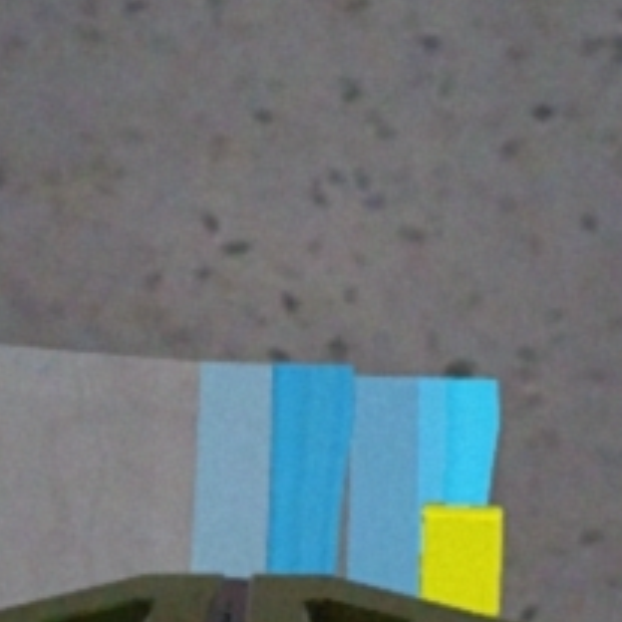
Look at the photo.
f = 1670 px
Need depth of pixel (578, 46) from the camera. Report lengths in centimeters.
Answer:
20.9 centimeters
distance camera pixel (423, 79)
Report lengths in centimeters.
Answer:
21.0 centimeters
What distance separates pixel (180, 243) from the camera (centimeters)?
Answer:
21.1 centimeters
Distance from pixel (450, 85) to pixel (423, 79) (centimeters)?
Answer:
0.3 centimeters
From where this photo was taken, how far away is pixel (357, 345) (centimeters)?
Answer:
20.9 centimeters
